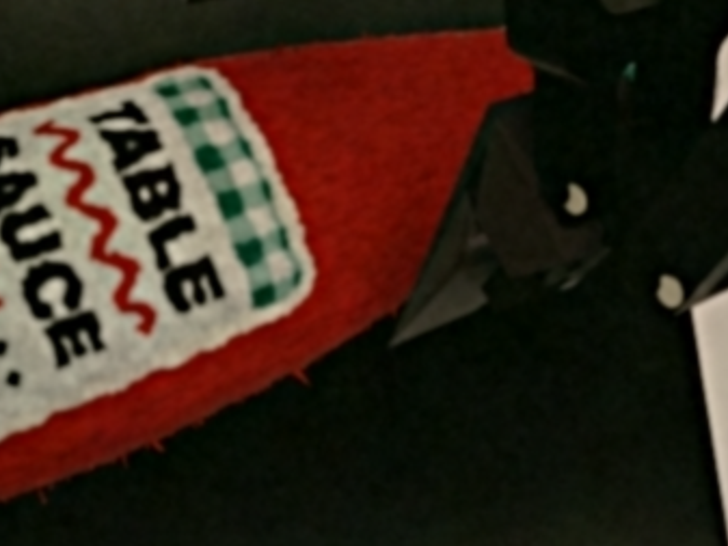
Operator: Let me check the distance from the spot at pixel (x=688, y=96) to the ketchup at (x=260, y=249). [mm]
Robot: Looks like 95 mm.
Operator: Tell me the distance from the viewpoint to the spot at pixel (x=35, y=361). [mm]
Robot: That's 210 mm.
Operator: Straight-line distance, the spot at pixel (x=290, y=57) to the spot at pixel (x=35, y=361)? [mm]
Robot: roughly 84 mm
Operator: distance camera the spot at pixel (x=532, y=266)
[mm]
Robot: 165 mm.
